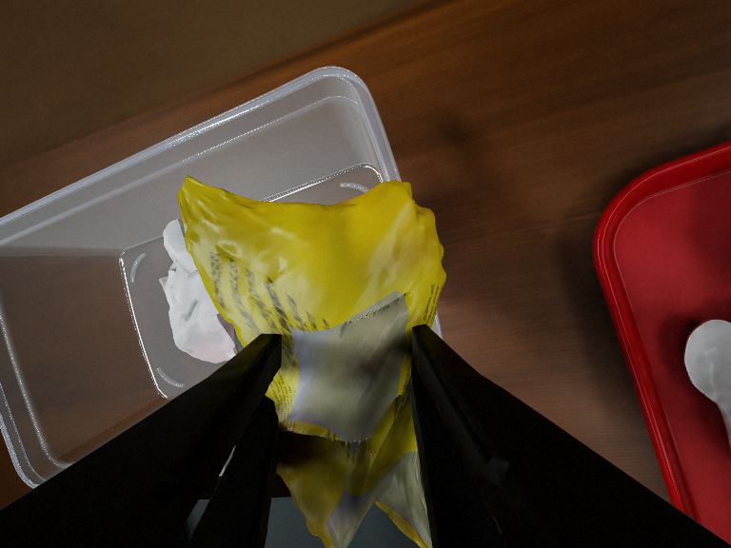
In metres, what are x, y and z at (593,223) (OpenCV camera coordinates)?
(0.155, -0.035, 0.197)

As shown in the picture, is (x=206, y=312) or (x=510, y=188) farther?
(x=206, y=312)

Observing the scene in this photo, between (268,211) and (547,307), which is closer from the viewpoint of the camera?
(268,211)

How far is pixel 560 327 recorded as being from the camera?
0.208m

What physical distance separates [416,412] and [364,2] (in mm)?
257

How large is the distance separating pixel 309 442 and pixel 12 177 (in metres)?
0.473

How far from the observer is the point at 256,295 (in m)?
0.083

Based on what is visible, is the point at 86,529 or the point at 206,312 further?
the point at 206,312

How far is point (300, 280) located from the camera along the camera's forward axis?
0.265 feet

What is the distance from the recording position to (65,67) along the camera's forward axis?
0.206 m

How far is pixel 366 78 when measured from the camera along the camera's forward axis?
22.2 centimetres

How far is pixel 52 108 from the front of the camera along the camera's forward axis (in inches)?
9.65

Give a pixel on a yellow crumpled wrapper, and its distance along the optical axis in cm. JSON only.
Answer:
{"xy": [383, 265], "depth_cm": 8.1}

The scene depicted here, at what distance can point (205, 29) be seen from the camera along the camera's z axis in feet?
0.650

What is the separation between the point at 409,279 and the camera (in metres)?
0.084

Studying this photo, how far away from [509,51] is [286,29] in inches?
6.24

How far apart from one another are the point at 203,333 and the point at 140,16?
0.729 ft

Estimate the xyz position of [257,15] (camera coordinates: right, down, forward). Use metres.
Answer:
(-0.073, -0.174, 0.195)
